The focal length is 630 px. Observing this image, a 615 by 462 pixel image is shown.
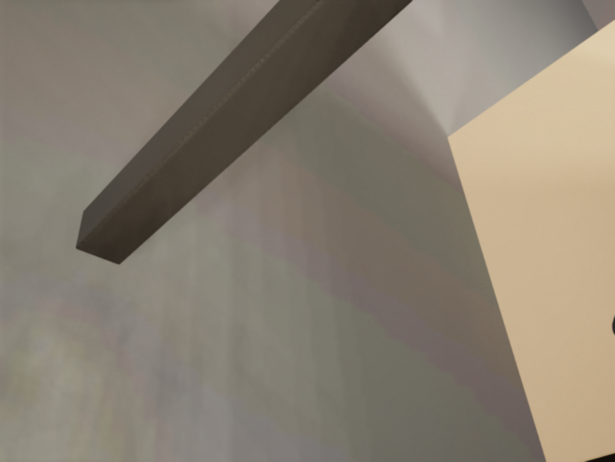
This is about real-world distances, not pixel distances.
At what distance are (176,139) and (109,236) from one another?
180 mm

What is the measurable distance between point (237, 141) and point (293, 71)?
0.104m

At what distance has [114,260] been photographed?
788 mm

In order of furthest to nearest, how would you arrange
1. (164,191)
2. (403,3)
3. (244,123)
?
1. (164,191)
2. (244,123)
3. (403,3)

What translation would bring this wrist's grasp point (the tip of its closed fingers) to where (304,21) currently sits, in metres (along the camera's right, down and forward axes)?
(0.000, -0.173, 0.458)

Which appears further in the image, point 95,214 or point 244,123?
point 95,214

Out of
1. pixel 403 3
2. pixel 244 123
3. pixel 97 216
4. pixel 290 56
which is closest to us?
pixel 403 3

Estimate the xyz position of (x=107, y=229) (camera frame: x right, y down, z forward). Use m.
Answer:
(-0.234, -0.002, 0.736)

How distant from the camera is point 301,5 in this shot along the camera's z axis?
0.530 m

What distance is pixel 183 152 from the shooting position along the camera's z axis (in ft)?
2.098

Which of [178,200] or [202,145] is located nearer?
[202,145]

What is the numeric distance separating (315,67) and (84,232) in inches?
14.54

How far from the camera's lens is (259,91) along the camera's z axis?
58.0 cm

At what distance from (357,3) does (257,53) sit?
0.102 metres

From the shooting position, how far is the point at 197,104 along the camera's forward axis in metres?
0.630

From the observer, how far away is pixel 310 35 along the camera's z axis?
53.4 centimetres

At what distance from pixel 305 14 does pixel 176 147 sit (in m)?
0.198

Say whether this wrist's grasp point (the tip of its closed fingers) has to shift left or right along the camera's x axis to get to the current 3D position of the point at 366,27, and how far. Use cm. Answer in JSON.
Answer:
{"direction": "right", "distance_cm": 5.2}

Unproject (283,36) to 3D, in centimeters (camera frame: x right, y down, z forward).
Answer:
(-2.0, -16.5, 53.5)

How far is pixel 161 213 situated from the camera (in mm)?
717

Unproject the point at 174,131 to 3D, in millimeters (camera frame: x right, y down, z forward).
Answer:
(-138, -103, 651)

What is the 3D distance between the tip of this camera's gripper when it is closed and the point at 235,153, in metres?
0.590

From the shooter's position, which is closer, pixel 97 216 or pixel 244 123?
pixel 244 123

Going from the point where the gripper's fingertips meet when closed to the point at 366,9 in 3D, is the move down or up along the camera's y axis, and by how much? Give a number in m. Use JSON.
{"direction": "up", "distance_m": 0.181}

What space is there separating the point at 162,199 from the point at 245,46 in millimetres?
203

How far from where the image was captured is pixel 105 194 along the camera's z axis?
753 millimetres

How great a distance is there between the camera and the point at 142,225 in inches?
28.85
